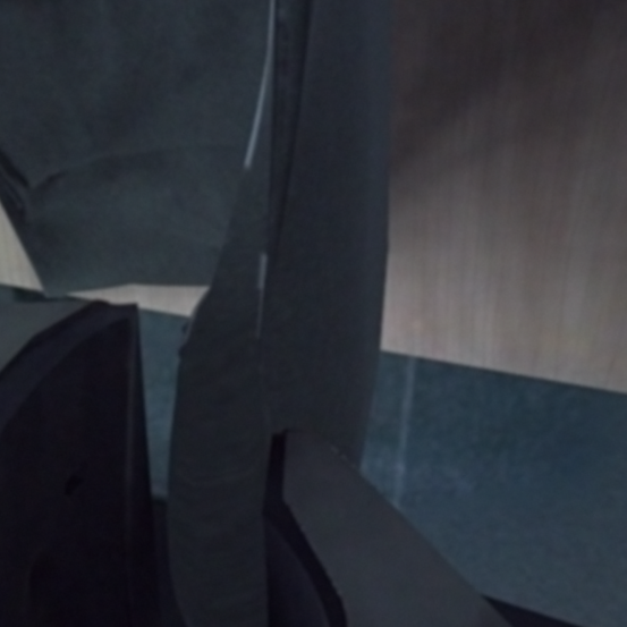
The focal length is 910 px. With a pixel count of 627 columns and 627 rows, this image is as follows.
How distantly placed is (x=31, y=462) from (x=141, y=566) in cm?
2.7

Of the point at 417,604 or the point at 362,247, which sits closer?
the point at 417,604

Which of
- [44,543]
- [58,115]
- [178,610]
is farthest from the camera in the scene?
[178,610]

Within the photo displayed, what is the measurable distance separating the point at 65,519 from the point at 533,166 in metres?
0.297

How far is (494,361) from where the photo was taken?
0.393m

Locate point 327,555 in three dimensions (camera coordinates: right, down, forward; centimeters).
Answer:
(0.1, 1.9, 7.2)

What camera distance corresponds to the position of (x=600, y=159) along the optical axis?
0.330 meters

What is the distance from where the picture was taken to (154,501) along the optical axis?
4.570 ft

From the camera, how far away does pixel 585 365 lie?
0.380 meters

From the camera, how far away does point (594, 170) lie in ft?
1.093

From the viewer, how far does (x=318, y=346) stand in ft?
0.394

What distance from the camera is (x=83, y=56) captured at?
14.35 inches

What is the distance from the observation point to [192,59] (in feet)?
1.068

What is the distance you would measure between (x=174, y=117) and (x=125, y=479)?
28.7 centimetres

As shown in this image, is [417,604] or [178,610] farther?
[178,610]

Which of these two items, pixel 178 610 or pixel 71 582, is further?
pixel 178 610

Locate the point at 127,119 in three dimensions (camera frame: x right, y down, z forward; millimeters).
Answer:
(-75, -78, 368)

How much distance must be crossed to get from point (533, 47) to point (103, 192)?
19.1 cm

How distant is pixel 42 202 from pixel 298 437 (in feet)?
1.157

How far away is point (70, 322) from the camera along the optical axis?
6.7 cm

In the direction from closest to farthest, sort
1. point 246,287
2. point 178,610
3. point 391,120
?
point 246,287 → point 391,120 → point 178,610

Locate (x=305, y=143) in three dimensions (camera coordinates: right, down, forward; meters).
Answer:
(-0.001, -0.019, 0.101)

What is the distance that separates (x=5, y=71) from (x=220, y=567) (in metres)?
0.344
